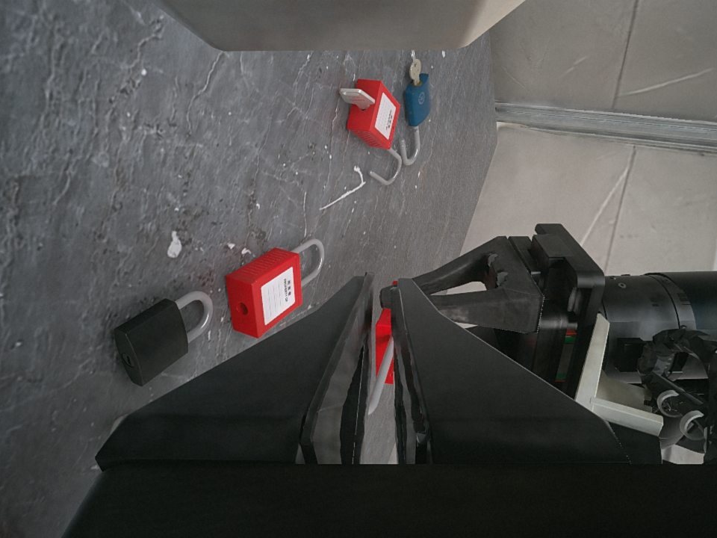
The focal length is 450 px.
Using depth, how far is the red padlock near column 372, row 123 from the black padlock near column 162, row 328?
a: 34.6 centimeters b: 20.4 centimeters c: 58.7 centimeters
b
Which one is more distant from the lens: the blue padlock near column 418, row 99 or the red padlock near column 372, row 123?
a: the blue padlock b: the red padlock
a
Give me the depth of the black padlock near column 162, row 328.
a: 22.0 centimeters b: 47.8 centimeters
a
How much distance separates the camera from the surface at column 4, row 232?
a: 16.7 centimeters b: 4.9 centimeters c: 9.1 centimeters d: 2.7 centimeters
a
